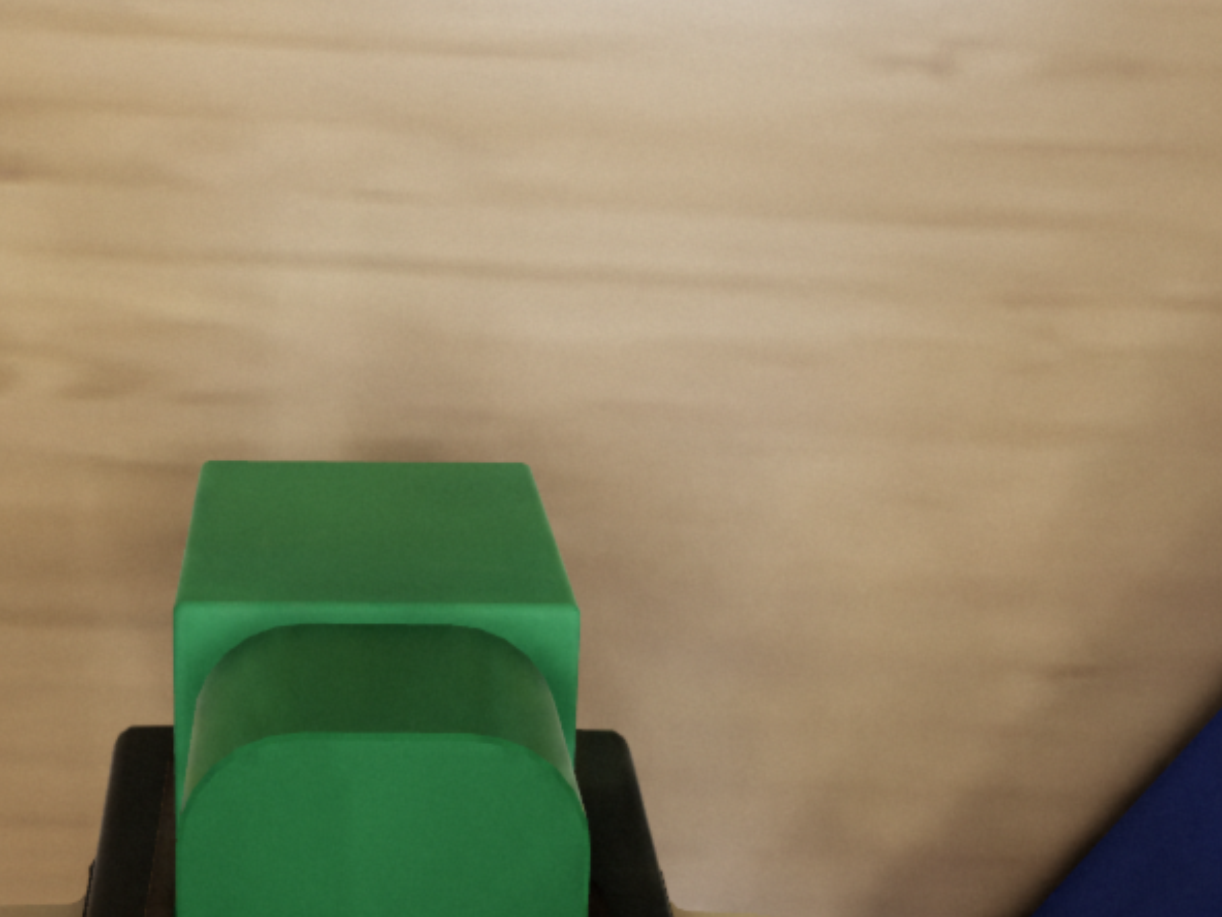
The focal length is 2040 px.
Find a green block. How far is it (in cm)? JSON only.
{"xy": [312, 738], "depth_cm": 13.6}
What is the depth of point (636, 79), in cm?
21.5
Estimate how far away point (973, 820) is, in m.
0.24
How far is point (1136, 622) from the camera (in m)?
0.23
